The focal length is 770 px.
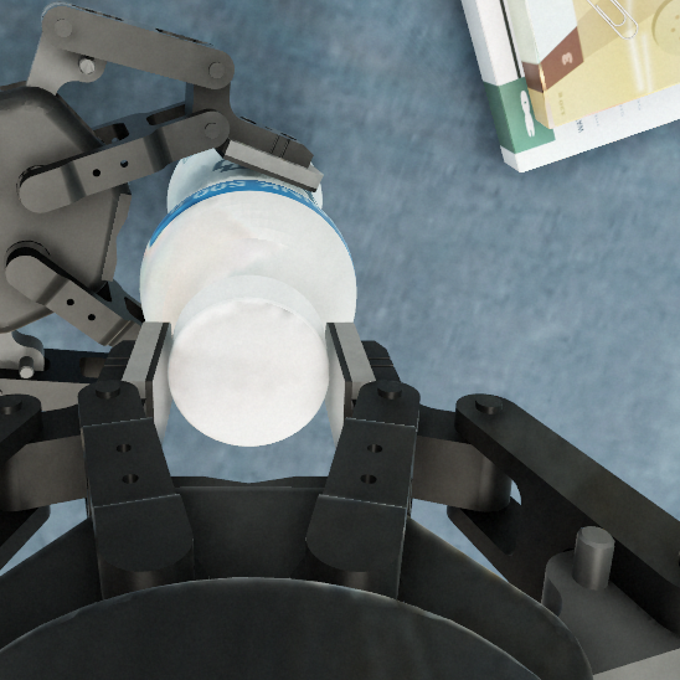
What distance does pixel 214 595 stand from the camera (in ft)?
0.21

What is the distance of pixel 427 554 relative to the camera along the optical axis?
0.374 ft

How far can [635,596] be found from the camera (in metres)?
0.12

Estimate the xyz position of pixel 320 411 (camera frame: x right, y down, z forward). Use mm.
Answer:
(-11, 36, 407)

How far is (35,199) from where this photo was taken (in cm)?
22.0

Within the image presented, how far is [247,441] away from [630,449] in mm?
301

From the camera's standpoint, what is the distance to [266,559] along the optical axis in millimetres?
110

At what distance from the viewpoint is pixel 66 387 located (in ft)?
0.86

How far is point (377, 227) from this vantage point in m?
0.37

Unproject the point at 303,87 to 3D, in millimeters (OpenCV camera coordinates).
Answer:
(-17, -114, 336)

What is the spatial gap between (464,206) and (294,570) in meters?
0.28

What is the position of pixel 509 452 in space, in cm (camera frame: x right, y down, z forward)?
(2.8, 1.9, 13.9)

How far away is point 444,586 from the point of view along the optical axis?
0.11 meters

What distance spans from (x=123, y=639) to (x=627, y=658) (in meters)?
0.07

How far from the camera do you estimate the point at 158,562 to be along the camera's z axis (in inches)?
3.74
